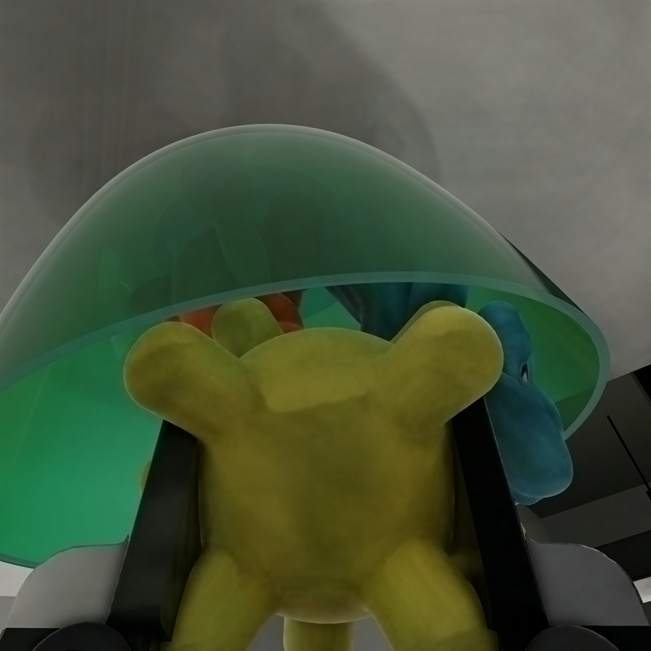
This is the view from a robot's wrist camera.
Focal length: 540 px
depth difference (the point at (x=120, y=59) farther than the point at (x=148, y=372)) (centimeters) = 5.5
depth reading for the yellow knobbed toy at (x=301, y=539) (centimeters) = 7.0
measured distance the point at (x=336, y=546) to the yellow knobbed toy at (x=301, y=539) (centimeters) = 0.5
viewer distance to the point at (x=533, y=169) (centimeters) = 18.0
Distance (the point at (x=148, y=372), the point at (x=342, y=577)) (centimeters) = 3.7
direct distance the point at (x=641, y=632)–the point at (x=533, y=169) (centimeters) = 15.1
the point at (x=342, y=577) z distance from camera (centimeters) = 7.1
